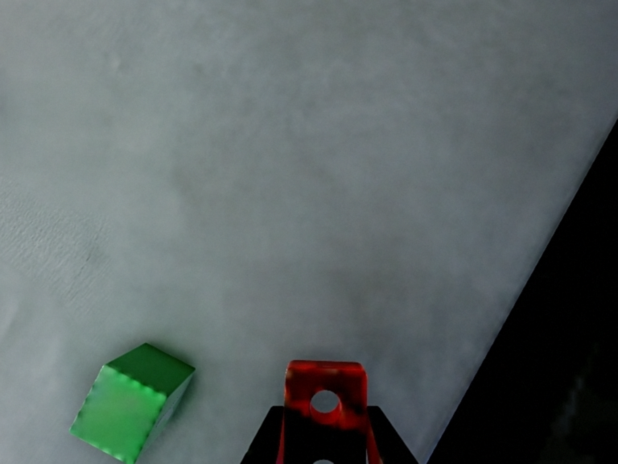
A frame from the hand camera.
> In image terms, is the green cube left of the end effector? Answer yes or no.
yes
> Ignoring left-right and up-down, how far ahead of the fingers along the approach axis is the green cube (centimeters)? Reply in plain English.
To be level with the green cube, the gripper must still advance 1.3 centimetres.
